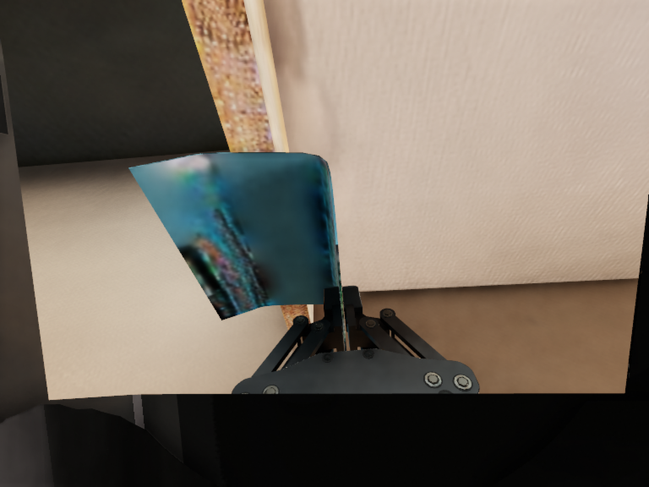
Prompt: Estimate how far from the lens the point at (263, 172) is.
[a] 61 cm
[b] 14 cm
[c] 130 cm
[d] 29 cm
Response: b

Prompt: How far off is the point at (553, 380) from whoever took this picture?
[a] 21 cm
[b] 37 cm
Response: a

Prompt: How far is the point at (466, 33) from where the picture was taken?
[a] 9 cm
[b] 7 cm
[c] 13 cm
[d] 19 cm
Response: c

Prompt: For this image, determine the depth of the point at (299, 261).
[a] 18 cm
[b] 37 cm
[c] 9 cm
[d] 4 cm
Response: a

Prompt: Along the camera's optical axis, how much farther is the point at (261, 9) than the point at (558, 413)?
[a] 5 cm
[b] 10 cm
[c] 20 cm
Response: b

